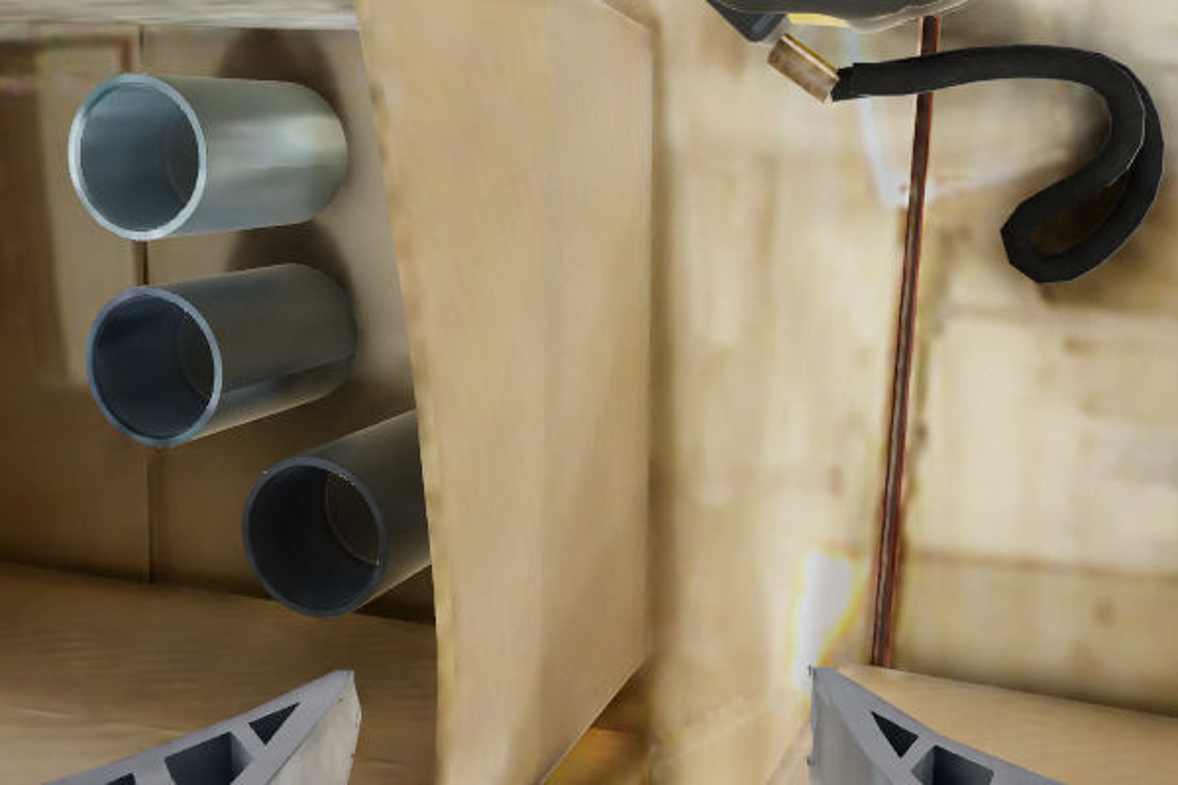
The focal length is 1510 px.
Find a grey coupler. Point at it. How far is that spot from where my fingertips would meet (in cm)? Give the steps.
Where the fingertips would meet: pixel (585, 766), depth ≈ 12.0 cm
Grey coupler: pixel (218, 332), depth ≈ 25.6 cm
Ahead = object depth - fingertip depth = 25.6 - 12.0 = 13.6 cm
Right of the fingertips ≈ -6.3 cm
Down from the fingertips ≈ -3.7 cm
Straight-line distance = √(ahead² + right² + down²) = √(13.6² + (-6.3)² + (-3.7)²) = 15.4 cm
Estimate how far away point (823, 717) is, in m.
0.111
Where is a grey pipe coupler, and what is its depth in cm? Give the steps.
Pixel: (315, 521)
Edge pixels: (316, 447), (374, 597)
Size in the image = √((374 - 316)² + (597 - 447)²) = 161 px
Real size ≈ 2.7 cm
Distance = focal length × real size / size in the image = 1510 × 2.7 / 161 = 25.3 cm
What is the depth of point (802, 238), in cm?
27.1
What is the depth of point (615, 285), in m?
0.256
